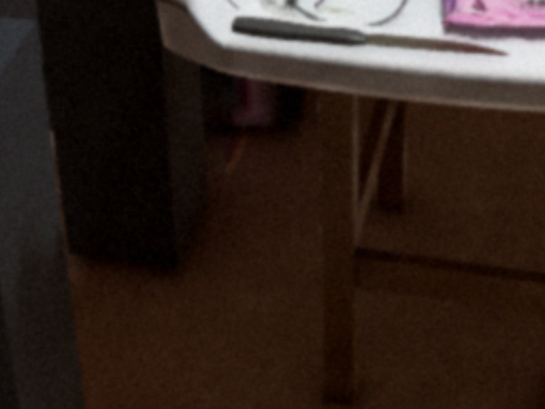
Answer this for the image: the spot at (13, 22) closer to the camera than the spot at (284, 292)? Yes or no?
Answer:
Yes.
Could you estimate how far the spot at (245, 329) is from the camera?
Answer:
1.69 meters.
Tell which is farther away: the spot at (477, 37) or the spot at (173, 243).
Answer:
The spot at (173, 243).
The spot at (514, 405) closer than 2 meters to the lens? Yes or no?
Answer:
Yes.
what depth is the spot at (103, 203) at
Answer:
1.72 meters.
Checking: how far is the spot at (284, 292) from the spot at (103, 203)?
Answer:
0.24 meters.
